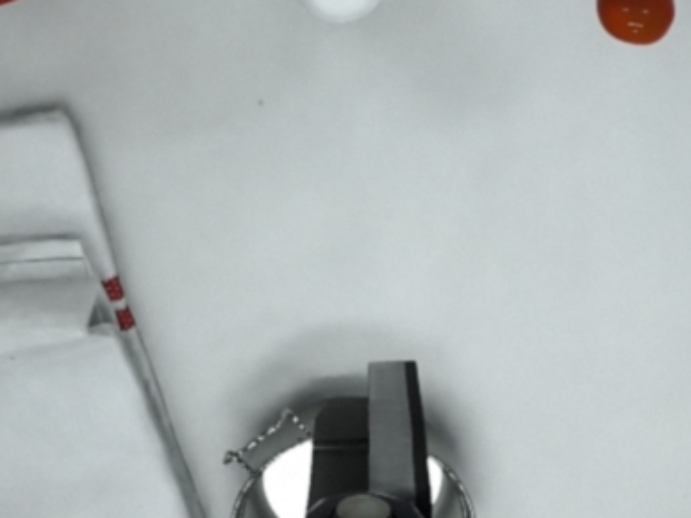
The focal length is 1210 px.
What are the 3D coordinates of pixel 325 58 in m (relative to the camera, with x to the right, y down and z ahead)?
(-0.007, -0.075, 0.447)

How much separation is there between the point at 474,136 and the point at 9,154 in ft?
0.58

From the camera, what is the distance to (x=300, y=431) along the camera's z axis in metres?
0.49

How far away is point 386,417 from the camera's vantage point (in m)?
0.14

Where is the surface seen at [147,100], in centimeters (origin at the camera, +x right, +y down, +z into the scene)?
(-7.5, -6.0, 45.5)

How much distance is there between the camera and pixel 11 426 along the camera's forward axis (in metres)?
0.50

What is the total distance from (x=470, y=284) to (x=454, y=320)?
1.8 centimetres

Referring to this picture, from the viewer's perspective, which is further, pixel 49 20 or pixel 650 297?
pixel 650 297

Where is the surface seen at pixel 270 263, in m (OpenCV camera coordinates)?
(-0.030, 0.002, 0.487)

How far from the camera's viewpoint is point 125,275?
1.605ft

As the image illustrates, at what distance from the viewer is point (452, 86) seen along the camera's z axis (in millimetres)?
453

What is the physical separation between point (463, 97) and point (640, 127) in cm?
7.0

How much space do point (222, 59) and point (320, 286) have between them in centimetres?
10.2

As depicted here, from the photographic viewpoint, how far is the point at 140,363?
0.50 m

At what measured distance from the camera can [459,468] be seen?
1.748 feet

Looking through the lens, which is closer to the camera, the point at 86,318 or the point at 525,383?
the point at 86,318

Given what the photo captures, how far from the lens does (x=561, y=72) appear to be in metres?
0.45

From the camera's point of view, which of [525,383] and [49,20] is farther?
[525,383]

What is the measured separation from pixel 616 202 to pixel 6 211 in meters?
0.24

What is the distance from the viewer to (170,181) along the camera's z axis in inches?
18.51

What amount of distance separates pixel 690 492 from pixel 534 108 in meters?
0.20
